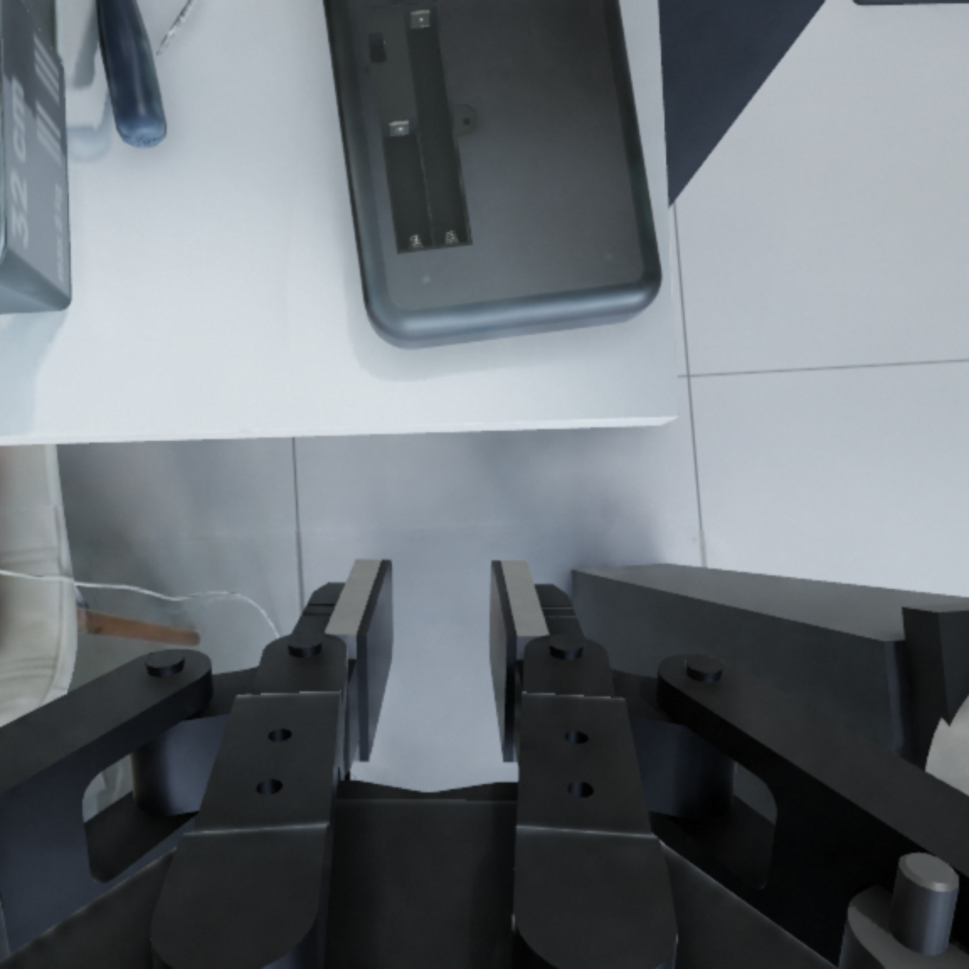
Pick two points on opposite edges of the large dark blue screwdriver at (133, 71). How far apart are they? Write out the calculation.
Actual size ≈ 2.2 cm
Edges: (106, 77), (156, 67)
Size in the image = sqrt((156 - 106)^2 + (77 - 67)^2) = 51 px
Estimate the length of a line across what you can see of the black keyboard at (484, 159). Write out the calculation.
Actual size ≈ 12.8 cm
Edges: (346, 178), (640, 139)
Size in the image = sqrt((640 - 346)^2 + (178 - 139)^2) = 297 px
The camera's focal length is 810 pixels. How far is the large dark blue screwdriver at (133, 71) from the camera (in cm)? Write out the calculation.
Depth = focal length * actual size / size in the image = 810 * 2.2 / 51 = 34.9 cm
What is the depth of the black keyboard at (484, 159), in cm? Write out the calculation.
Depth = focal length * actual size / size in the image = 810 * 12.8 / 297 = 34.9 cm
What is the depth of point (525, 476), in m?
1.174
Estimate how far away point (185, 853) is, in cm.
6.6
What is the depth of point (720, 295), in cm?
120.4
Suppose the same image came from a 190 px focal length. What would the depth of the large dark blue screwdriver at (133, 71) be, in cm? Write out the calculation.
Depth = focal length * actual size / size in the image = 190 * 2.2 / 51 = 8.2 cm
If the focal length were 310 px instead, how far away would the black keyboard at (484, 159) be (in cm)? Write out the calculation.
Depth = focal length * actual size / size in the image = 310 * 12.8 / 297 = 13.4 cm
